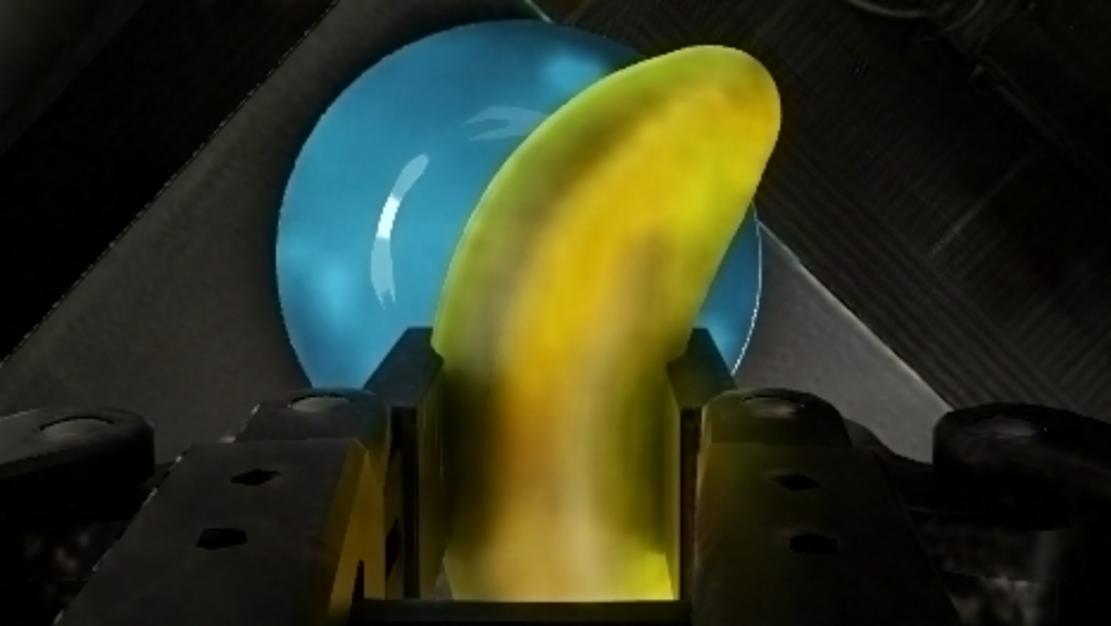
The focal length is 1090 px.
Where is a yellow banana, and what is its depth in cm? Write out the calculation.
Position in the image: (531, 465)
Edge pixels: (442, 289), (687, 345)
Apparent size = √((687 - 442)² + (345 - 289)²) = 251 px
Physical size ≈ 2.8 cm
Distance = focal length × physical size / apparent size = 1090 × 2.8 / 251 = 12.2 cm
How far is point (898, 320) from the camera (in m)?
0.999
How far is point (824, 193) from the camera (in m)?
0.989
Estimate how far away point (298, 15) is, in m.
0.968
